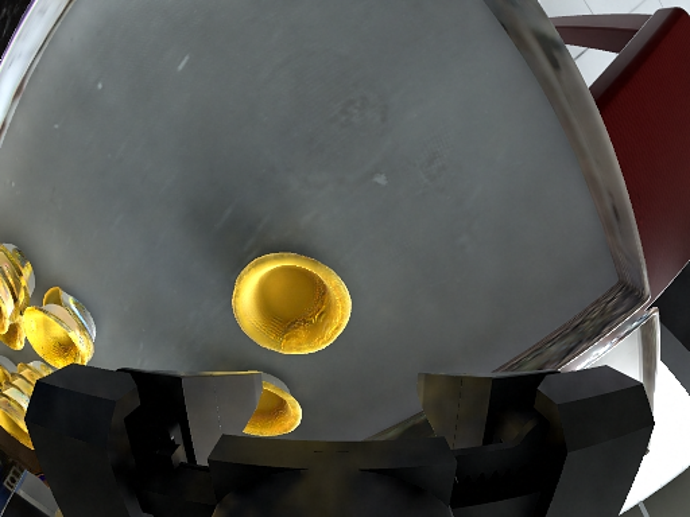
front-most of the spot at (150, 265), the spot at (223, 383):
The spot at (223, 383).
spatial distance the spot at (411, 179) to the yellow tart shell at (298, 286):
0.086 m.
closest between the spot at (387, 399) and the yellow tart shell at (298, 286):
The yellow tart shell at (298, 286).
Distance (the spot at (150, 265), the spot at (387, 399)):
0.191 m.
